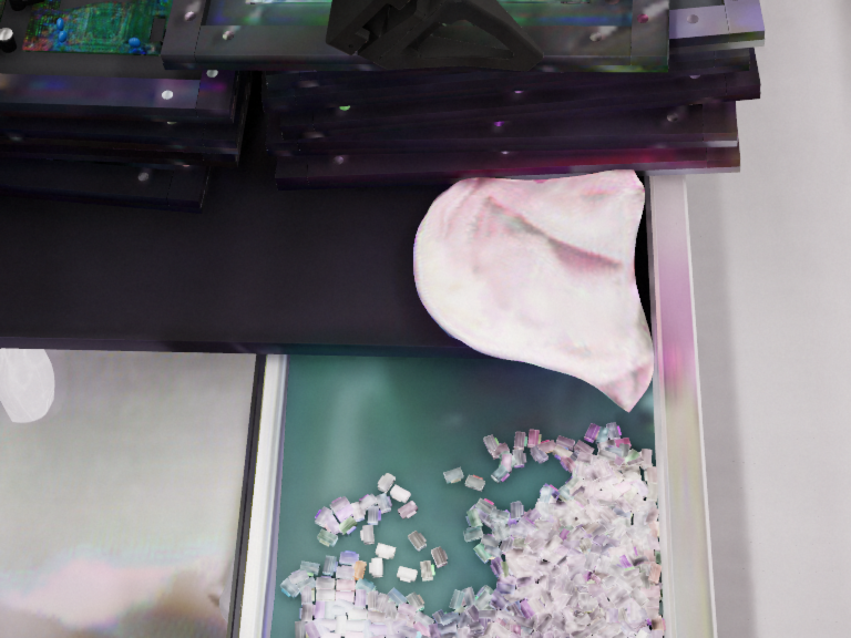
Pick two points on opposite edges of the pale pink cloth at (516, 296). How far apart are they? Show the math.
True span ≈ 11.7 cm
Edge pixels: (421, 302), (637, 290)
Span in pixels = √((637 - 421)² + (302 - 290)²) = 216 px
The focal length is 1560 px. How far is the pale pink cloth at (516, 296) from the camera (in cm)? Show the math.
Distance = focal length × true span / span in pixels = 1560 × 11.7 / 216 = 84.5 cm
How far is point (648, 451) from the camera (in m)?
0.827
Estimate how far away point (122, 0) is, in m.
0.905
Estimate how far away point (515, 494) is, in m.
0.822
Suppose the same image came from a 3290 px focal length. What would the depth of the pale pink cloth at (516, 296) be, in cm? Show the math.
Distance = focal length × true span / span in pixels = 3290 × 11.7 / 216 = 178.2 cm
